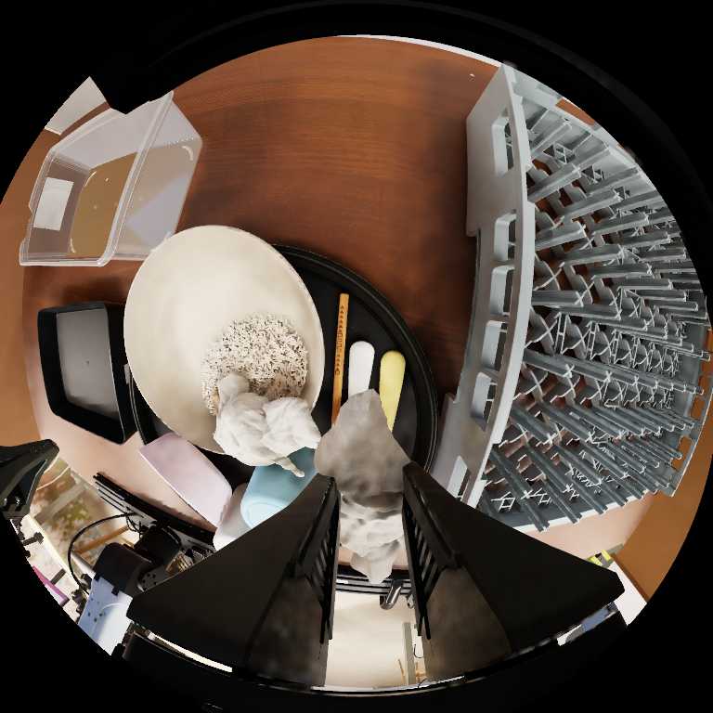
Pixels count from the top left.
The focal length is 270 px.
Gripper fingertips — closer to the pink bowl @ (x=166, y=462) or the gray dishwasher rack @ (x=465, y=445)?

Go with the gray dishwasher rack.

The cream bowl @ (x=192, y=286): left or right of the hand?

Left, no doubt.

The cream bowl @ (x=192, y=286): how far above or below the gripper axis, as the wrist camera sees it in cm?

Moving 6.7 cm up aligns it.

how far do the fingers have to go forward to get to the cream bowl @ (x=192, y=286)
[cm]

15.4 cm or so.

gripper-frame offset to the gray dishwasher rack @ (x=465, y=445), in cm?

The gripper should go 7.9 cm right, 5.4 cm down and 8.5 cm forward.

